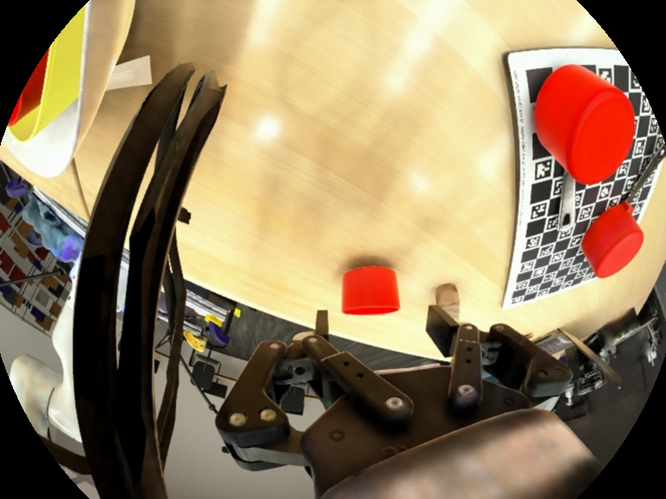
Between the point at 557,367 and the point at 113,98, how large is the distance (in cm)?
30.6

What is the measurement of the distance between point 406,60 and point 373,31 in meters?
0.02

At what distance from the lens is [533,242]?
6.37 inches

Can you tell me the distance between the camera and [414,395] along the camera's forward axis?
0.07 metres

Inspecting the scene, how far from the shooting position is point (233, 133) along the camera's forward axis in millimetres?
130

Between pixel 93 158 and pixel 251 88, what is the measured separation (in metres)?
0.19

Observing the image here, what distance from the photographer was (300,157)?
142mm

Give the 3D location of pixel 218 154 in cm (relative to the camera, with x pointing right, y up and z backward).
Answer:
(-7.7, 6.5, -14.2)

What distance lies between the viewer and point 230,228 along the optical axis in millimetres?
200

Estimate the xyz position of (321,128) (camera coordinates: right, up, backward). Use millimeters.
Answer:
(-7, 69, -125)

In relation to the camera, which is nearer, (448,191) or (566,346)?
(448,191)

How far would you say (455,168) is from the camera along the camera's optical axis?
0.13 metres

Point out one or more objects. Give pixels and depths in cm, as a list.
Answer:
- small red measuring cup (377, 290): 18.9 cm

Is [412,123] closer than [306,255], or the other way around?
[412,123]

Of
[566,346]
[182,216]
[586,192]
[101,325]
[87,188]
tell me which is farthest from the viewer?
[566,346]

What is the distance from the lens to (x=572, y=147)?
64 millimetres

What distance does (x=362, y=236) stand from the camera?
19.3 cm

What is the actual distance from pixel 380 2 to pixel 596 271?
0.884 ft
